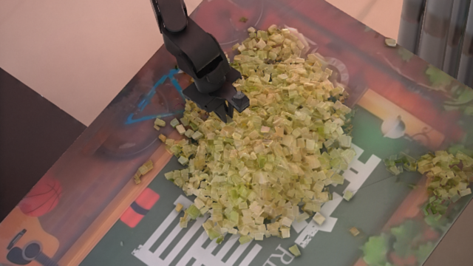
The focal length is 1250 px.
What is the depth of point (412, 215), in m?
2.383
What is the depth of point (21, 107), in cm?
311.1
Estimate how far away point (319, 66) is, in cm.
252.6
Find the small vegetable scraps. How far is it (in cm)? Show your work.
Position in the image: (148, 168)
Edges: (135, 180), (151, 161)
Apparent size = sqrt((151 - 135)**2 + (180 - 161)**2) = 25 px
Physical size ~ 5.1 cm
Distance = focal length * physical size / apparent size = 1250 * 5.1 / 25 = 255.0 cm
